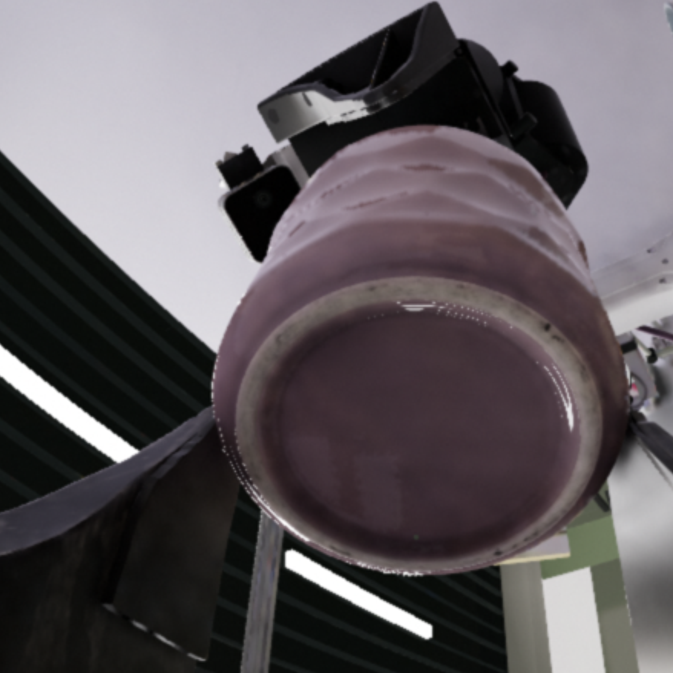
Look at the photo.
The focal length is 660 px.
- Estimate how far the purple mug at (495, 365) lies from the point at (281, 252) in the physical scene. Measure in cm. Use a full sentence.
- Between the point at (281, 252) and the purple mug at (495, 365), the distance is 4.5 cm.
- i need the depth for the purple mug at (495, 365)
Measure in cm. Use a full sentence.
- The distance between the lens and the purple mug at (495, 365) is 11.3 cm.
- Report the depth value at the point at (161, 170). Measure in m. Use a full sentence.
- Along the camera's viewing axis, the point at (161, 170) is 0.877 m out.
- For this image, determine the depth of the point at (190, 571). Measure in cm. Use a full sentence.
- Seen from the camera, the point at (190, 571) lies at a depth of 11.6 cm.
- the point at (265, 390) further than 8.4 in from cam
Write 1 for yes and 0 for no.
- 0
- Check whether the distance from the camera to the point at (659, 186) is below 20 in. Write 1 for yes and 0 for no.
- 0
